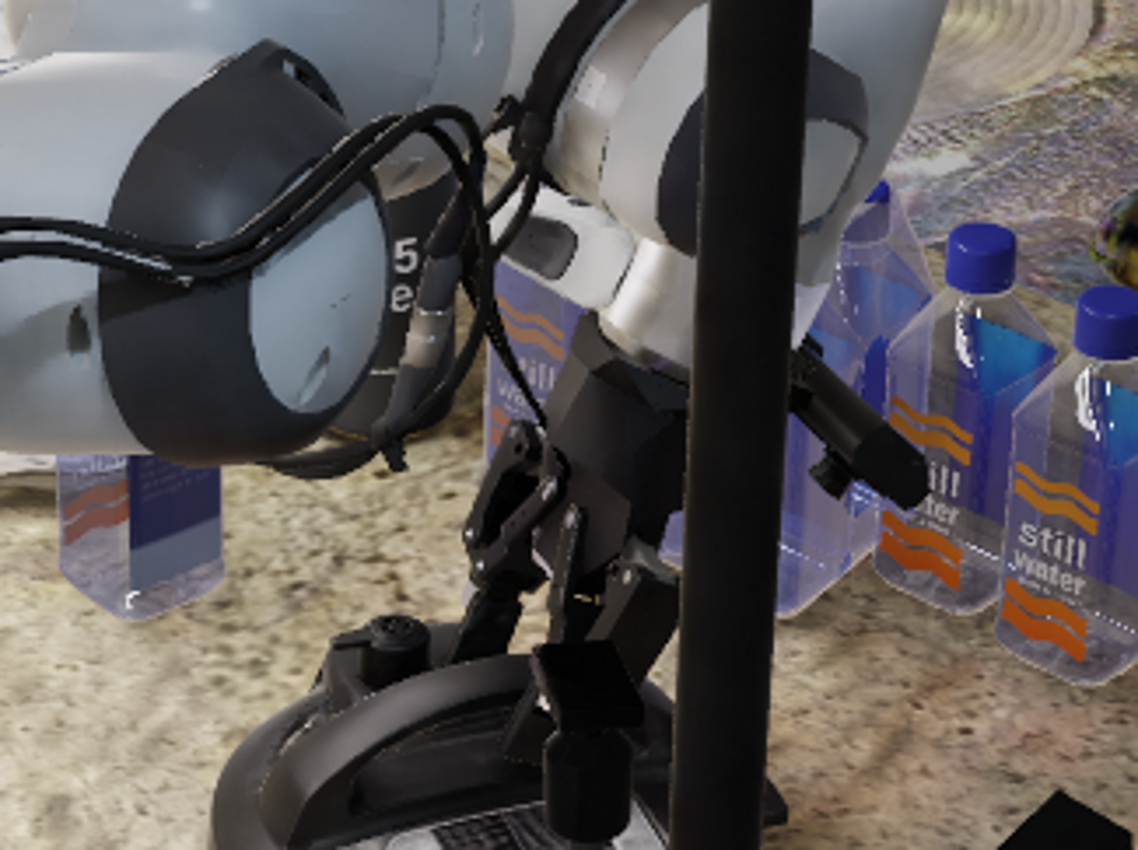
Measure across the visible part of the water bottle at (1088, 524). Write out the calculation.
Actual size ≈ 18.2 cm
Edges: (1070, 681), (1116, 287)
Apparent size = √((1116 − 1070)² + (681 − 287)²) = 397 px
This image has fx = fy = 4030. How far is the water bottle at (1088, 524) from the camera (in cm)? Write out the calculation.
Depth = focal length × actual size ÷ apparent size = 4030 × 18.2 ÷ 397 = 184.8 cm
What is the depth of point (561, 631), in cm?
157.7
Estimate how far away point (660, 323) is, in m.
1.540
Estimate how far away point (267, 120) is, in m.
1.092
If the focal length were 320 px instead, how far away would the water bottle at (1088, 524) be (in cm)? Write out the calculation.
Depth = focal length × actual size ÷ apparent size = 320 × 18.2 ÷ 397 = 14.7 cm
